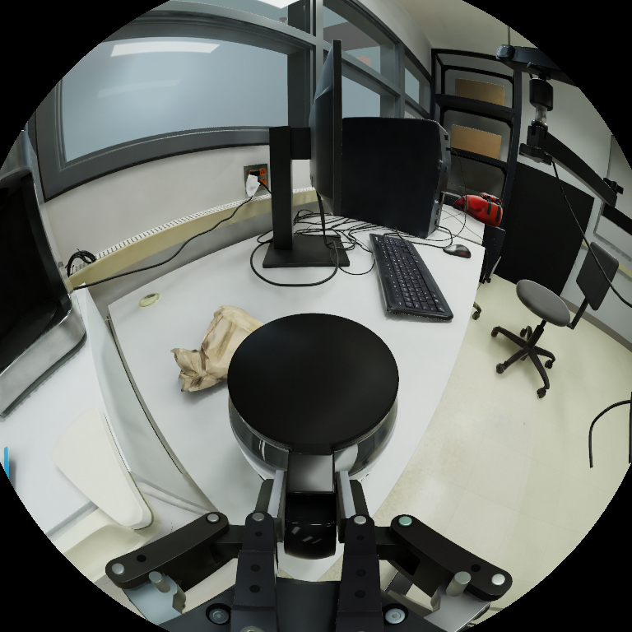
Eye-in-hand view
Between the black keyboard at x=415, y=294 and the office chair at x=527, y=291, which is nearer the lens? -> black keyboard
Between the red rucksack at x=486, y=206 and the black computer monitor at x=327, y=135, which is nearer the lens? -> black computer monitor
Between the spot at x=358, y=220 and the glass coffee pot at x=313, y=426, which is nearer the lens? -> glass coffee pot at x=313, y=426
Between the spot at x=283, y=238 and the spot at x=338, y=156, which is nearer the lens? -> spot at x=338, y=156
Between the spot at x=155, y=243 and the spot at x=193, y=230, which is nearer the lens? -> spot at x=155, y=243
